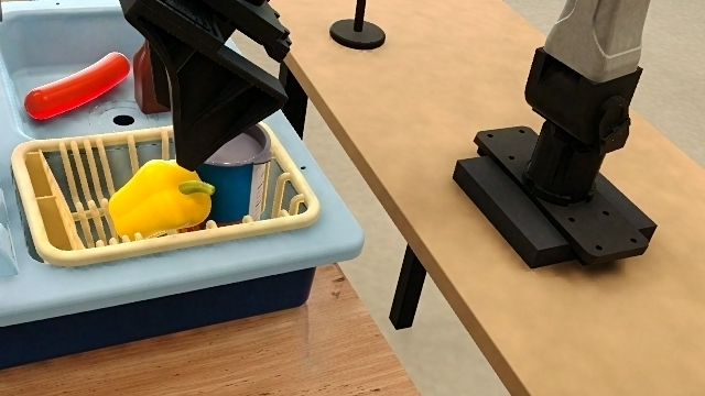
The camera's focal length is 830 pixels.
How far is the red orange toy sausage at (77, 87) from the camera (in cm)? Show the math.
Physical size ~ 2.5 cm
Endpoints: (72, 75), (84, 102)
Apparent size = sqrt((84 - 72)**2 + (102 - 75)**2) = 30 px
Depth = focal length * physical size / apparent size = 830 * 2.5 / 30 = 69.2 cm
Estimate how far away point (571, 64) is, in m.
0.68
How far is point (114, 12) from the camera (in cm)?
77.3
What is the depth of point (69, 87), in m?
0.71
